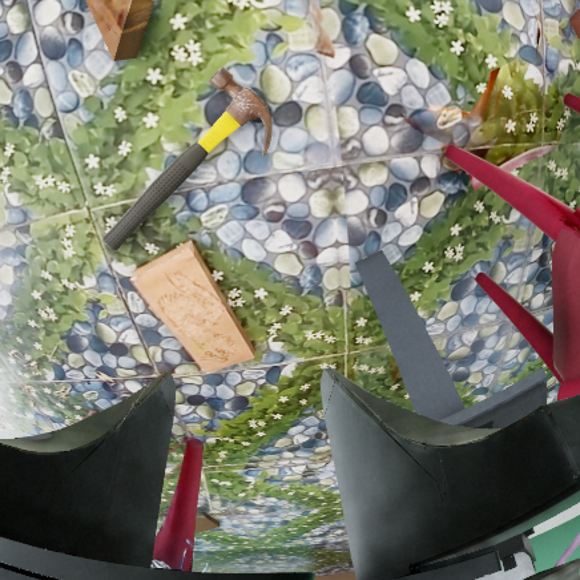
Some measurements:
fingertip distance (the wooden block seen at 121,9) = 41.2 cm
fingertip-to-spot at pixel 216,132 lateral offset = 3.7 cm left
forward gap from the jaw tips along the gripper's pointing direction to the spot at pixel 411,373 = 15.3 cm
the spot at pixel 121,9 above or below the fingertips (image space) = above
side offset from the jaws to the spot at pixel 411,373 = 19.6 cm right
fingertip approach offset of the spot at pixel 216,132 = 42.5 cm
